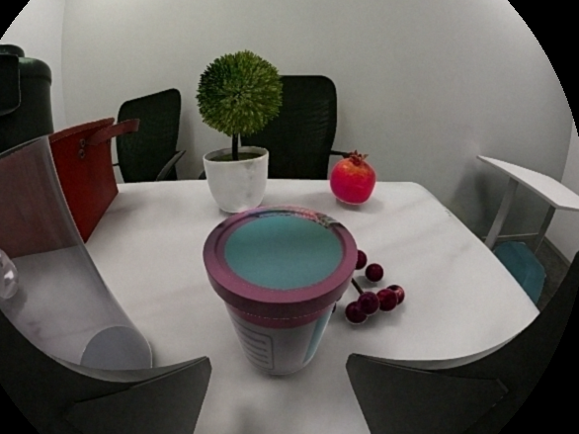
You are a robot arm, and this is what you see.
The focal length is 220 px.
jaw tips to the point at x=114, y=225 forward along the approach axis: 21 centimetres
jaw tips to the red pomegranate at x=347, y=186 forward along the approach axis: 24 centimetres
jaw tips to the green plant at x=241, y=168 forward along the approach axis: 21 centimetres
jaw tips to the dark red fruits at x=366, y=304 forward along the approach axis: 5 centimetres
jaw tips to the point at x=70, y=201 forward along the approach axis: 15 centimetres
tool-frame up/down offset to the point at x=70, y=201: 6 centimetres up
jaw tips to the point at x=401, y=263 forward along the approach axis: 12 centimetres
